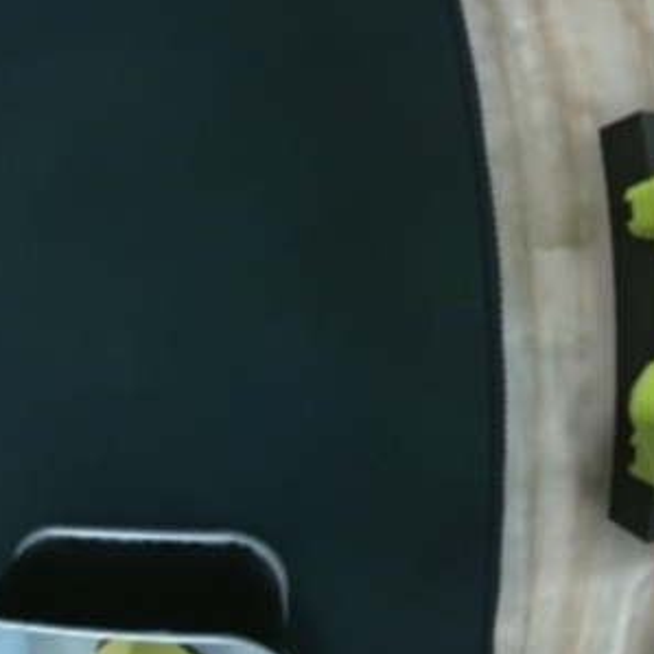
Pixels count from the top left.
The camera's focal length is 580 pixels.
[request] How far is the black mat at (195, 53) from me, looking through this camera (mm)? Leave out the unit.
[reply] 112
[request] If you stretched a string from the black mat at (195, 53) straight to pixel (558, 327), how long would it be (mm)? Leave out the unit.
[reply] 102
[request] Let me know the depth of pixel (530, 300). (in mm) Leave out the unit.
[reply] 129
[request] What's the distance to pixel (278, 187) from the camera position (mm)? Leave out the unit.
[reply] 116
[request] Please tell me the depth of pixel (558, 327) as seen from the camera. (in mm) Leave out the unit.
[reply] 130
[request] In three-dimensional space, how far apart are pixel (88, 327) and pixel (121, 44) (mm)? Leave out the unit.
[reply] 62
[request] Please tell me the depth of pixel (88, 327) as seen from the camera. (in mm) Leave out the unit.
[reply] 112
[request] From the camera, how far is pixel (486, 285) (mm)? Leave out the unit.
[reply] 123
